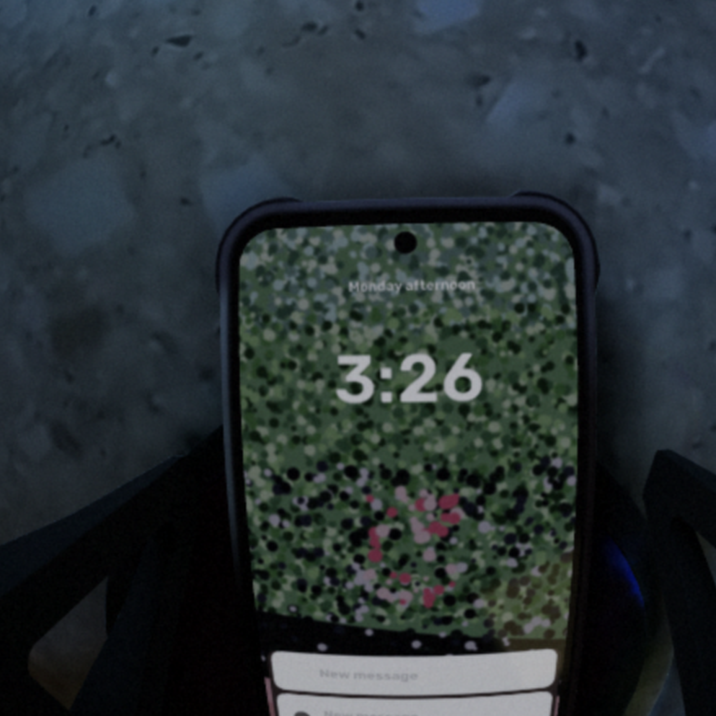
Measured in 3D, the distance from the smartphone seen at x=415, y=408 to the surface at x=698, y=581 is 6.9 centimeters.
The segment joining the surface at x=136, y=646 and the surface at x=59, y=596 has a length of 3.1 centimeters.
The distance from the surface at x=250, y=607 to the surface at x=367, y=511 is 3.8 centimeters.
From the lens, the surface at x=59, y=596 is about 6.5 centimeters away.
